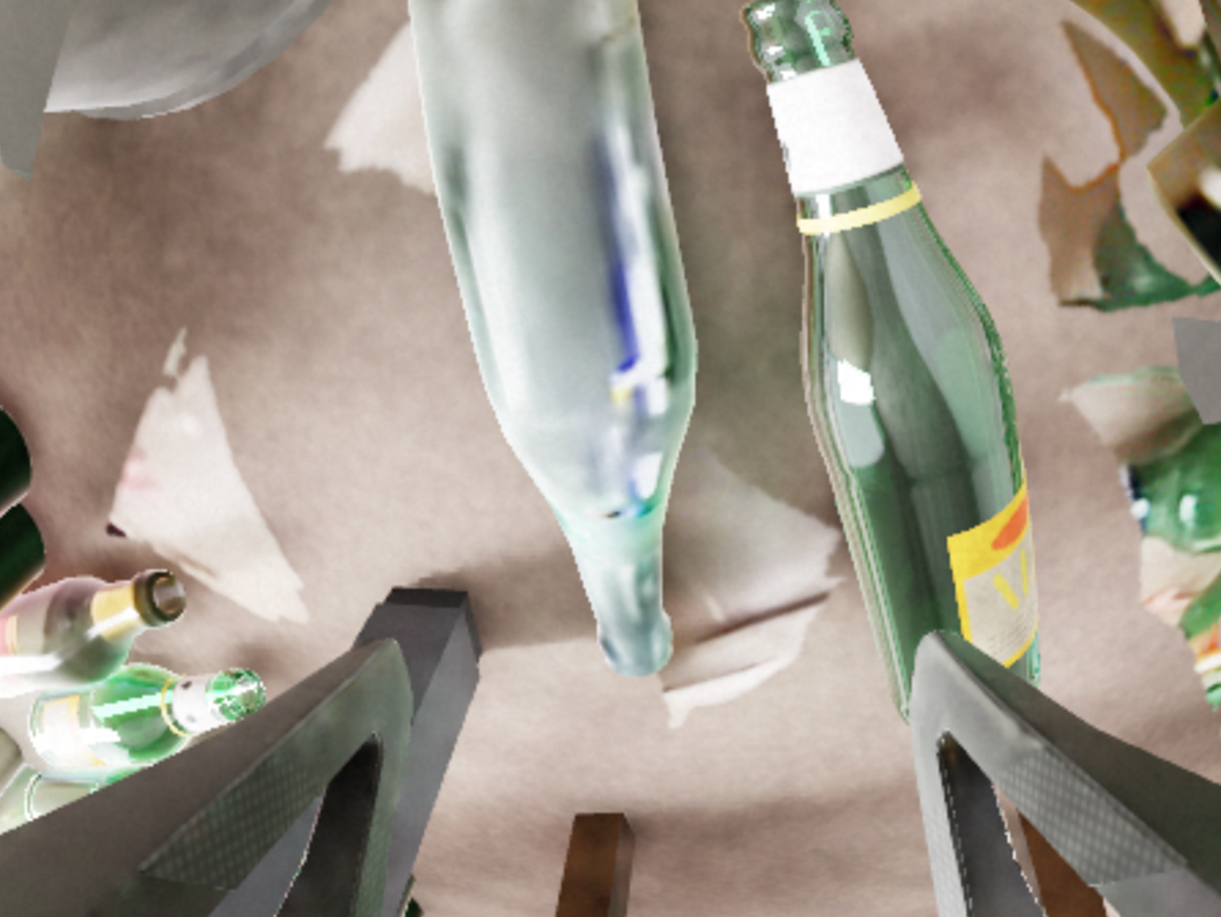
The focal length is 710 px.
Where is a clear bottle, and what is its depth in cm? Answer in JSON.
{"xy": [488, 88], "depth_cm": 15.4}
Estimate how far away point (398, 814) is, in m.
0.219
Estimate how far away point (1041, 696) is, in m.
0.074
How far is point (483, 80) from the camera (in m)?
0.153
